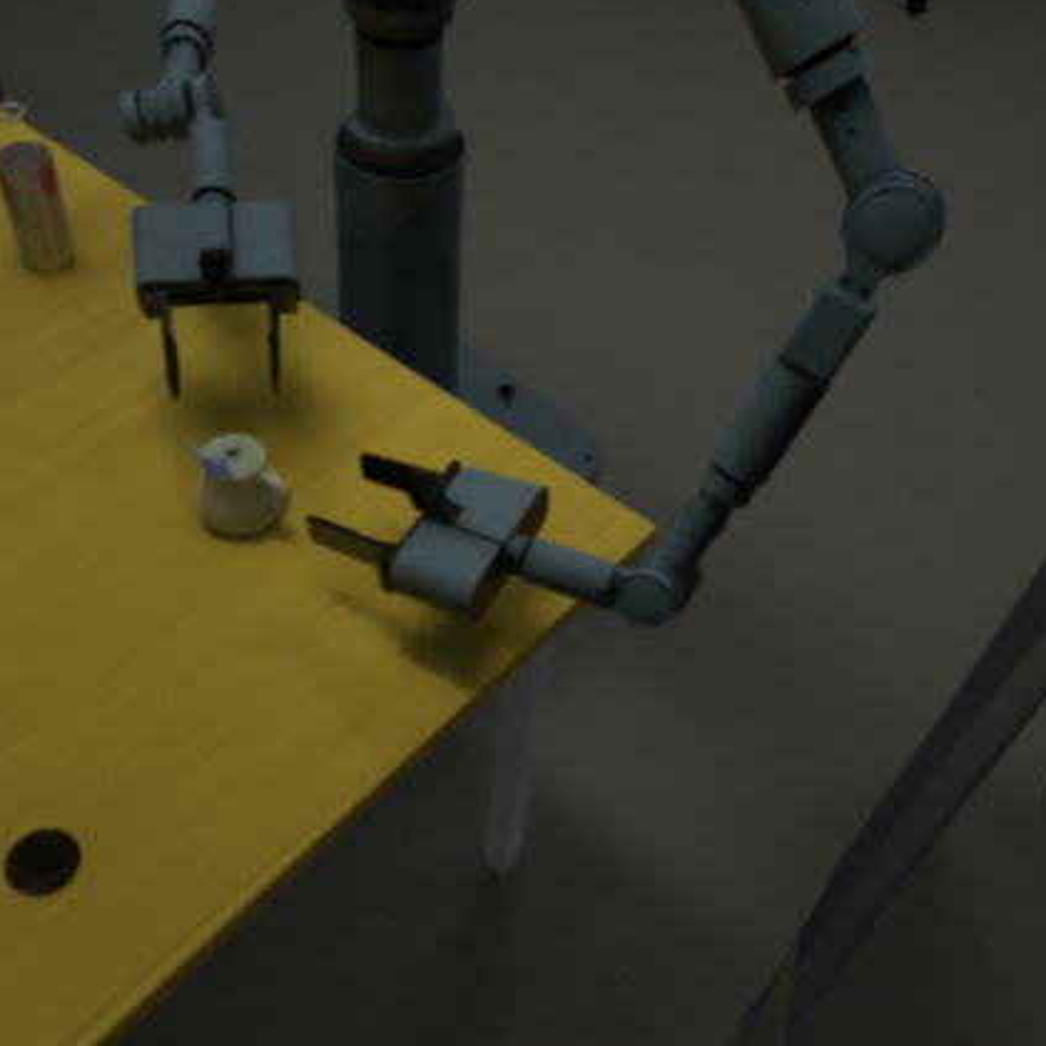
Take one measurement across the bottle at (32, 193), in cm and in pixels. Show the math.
Real size ≈ 20.1 cm
Endpoints: (3, 92), (55, 273)
Apparent size = √((55 − 3)² + (273 − 92)²) = 188 px
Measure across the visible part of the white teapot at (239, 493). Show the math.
Real size ≈ 9.5 cm
Endpoints: (197, 483), (290, 507)
Apparent size = √((290 − 197)² + (507 − 483)²) = 96 px
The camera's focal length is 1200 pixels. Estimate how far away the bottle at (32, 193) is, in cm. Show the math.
Depth = focal length × real size ÷ apparent size = 1200 × 20.1 ÷ 188 = 128.3 cm
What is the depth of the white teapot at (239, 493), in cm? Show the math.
Depth = focal length × real size ÷ apparent size = 1200 × 9.5 ÷ 96 = 118.8 cm
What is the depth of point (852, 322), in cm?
91.0
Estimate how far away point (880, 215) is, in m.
0.88
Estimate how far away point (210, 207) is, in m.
1.16
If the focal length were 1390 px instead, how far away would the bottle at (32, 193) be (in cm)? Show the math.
Depth = focal length × real size ÷ apparent size = 1390 × 20.1 ÷ 188 = 148.6 cm
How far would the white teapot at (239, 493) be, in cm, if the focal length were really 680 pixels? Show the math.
Depth = focal length × real size ÷ apparent size = 680 × 9.5 ÷ 96 = 67.3 cm
